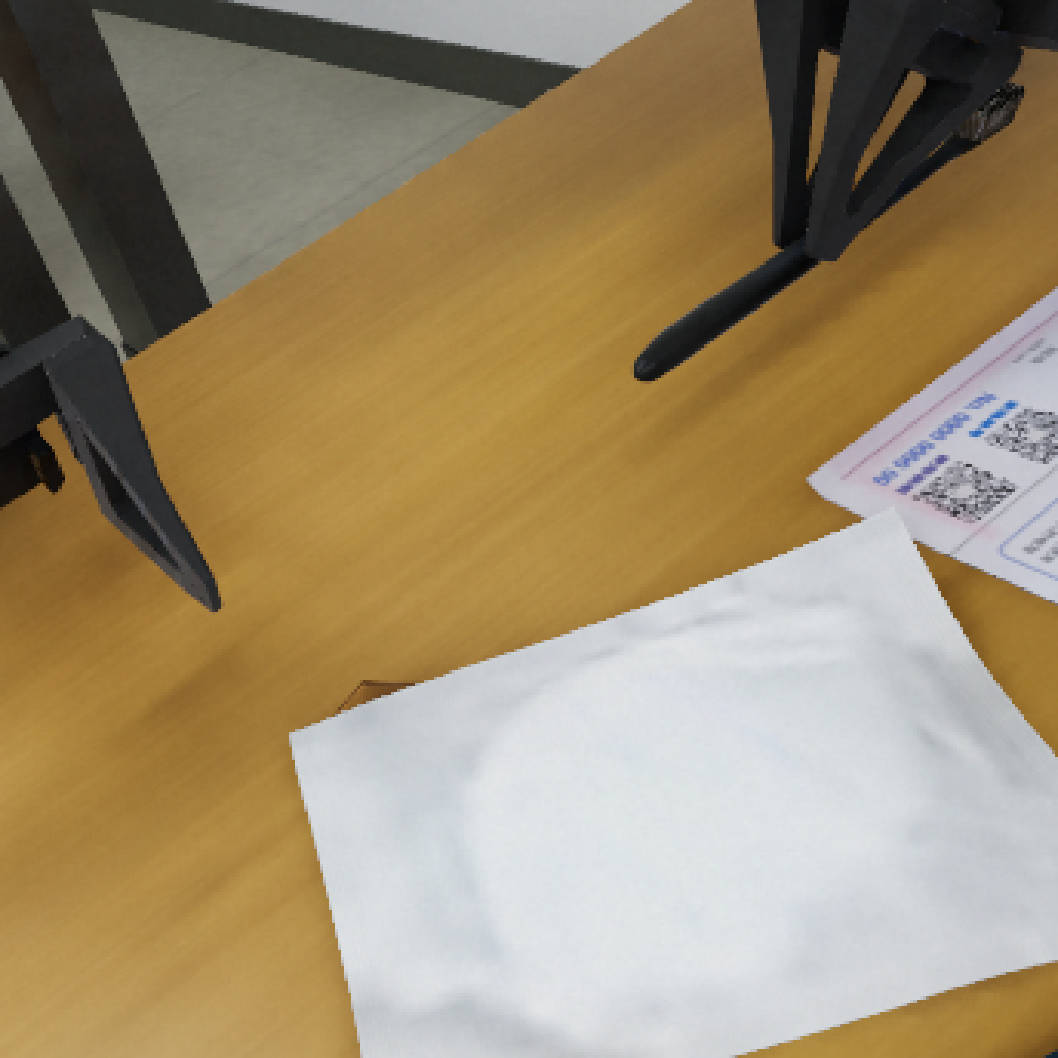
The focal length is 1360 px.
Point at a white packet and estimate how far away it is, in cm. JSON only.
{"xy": [653, 856], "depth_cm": 34.8}
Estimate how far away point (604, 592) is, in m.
0.434
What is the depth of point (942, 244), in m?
0.514
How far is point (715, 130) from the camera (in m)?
0.629
